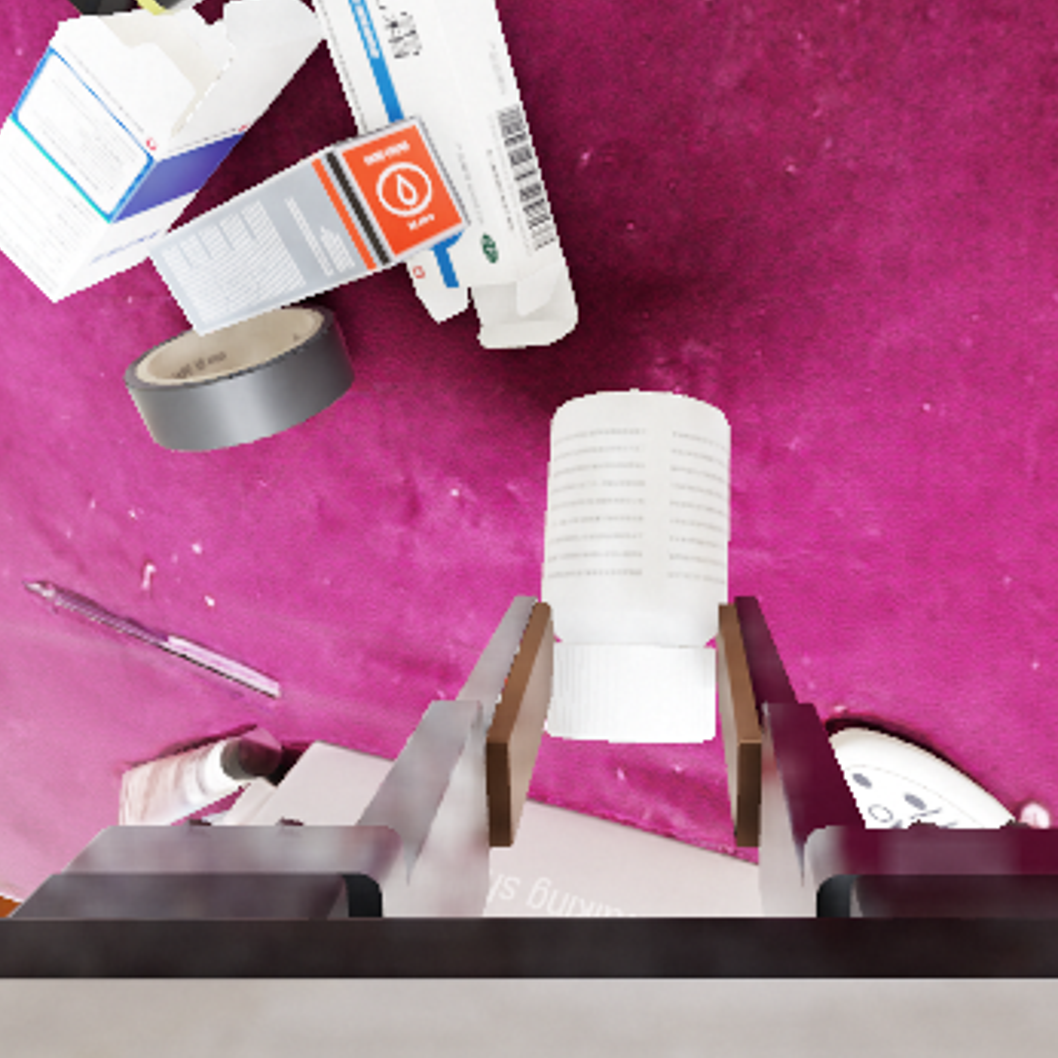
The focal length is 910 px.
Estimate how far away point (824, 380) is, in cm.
23.6
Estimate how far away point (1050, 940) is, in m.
0.060
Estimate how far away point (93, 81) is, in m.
0.214
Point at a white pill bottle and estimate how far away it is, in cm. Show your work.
Position in the image: (658, 561)
Edge pixels: (634, 391), (634, 641)
Size in the image = 641 − 391 = 250 px
Real size ≈ 4.2 cm
Distance from the camera = focal length × real size ÷ size in the image = 910 × 4.2 ÷ 250 = 15.3 cm
